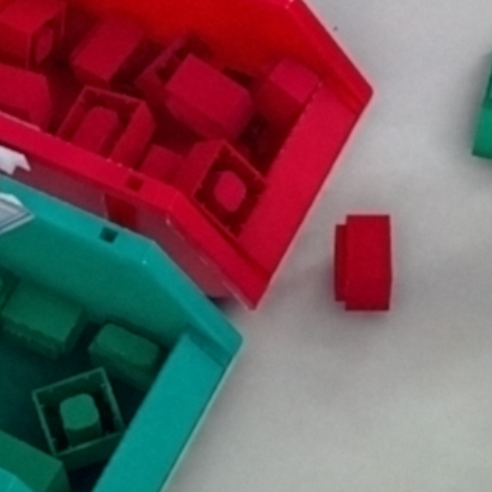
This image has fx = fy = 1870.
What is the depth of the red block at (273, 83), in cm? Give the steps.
True span ≈ 2.3 cm
Opposite edges: (258, 71), (300, 105)
Apparent span = √((300 − 258)² + (105 − 71)²) = 54 px
Distance from the camera = focal length × true span / apparent span = 1870 × 2.3 / 54 = 79.6 cm
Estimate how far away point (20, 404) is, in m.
0.783
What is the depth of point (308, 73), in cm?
80.5
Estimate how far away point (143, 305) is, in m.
0.760
